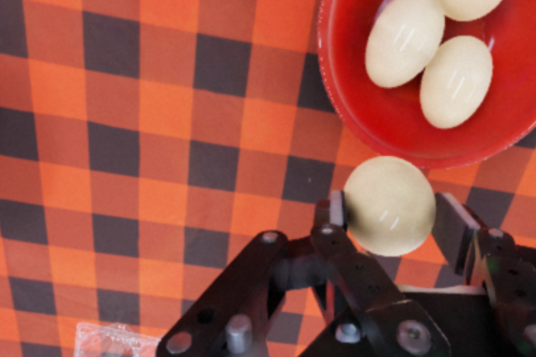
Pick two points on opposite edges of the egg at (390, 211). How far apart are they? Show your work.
Real span ~ 4.7 cm
Edge pixels: (385, 156), (395, 256)
Apparent span = sqrt((395 - 385)**2 + (256 - 156)**2) = 100 px
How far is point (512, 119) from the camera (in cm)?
23.5
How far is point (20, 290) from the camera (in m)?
0.331
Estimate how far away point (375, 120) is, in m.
0.253
